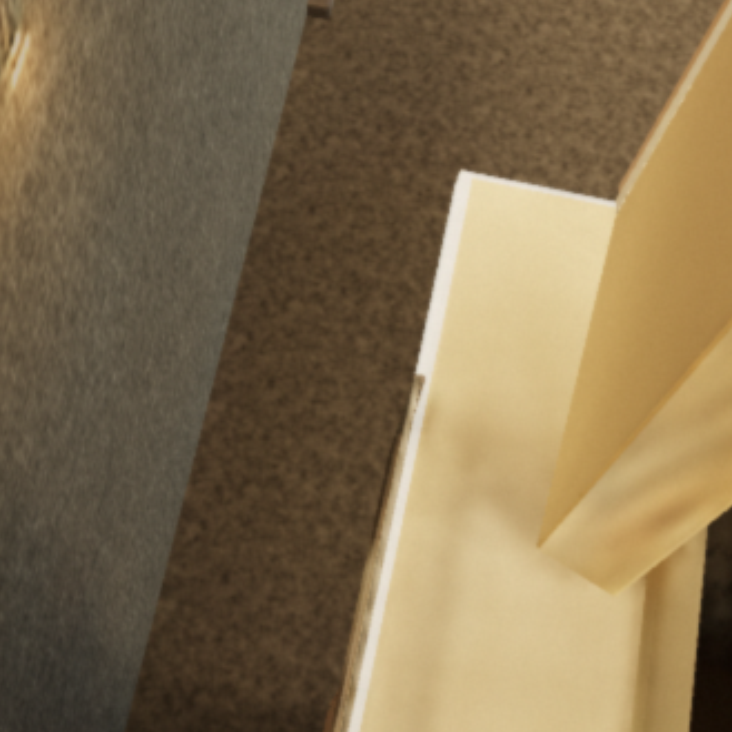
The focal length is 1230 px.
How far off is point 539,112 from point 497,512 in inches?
36.02

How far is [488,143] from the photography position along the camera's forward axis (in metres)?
1.07

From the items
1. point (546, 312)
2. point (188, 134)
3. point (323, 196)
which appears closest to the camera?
point (546, 312)

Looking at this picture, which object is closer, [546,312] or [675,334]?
[675,334]

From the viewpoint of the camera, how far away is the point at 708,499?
0.17 m

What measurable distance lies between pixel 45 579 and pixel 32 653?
0.04m

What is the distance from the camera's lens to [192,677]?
86.3 cm

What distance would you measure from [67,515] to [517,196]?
38.6cm

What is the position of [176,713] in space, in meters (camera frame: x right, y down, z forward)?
(-0.133, 0.245, 0.851)

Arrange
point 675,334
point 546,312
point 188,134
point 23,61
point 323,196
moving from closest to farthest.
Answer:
point 675,334, point 546,312, point 23,61, point 188,134, point 323,196

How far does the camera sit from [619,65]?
1122mm

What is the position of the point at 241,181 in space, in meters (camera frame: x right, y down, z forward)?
(-0.092, -0.136, 0.910)

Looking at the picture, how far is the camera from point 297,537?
91.4 cm

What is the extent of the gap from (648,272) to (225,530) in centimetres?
74.4

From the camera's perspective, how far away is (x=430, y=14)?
112.3 cm

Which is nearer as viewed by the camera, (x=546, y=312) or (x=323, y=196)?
(x=546, y=312)

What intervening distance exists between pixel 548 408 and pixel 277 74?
80.4cm

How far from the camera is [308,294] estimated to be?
39.23 inches

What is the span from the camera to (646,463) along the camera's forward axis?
172 mm

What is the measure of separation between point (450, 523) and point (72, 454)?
0.38 metres

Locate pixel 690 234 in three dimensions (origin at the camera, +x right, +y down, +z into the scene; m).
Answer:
(0.043, -0.017, 0.171)

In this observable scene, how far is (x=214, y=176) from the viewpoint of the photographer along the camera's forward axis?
80.0 cm
